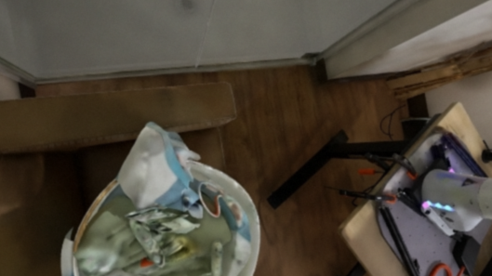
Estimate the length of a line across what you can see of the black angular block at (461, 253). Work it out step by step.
Real span ≈ 8.4 cm
Opposite edges: (452, 251), (476, 258)
Span in pixels = √((476 − 452)² + (258 − 251)²) = 25 px
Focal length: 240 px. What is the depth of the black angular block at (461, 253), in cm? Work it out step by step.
Distance = focal length × real span / span in pixels = 240 × 8.4 / 25 = 80.6 cm
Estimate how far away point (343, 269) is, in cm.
162.5
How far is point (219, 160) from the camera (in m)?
0.923
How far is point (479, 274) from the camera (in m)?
0.896
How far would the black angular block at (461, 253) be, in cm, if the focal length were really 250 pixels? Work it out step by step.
Distance = focal length × real span / span in pixels = 250 × 8.4 / 25 = 84.0 cm
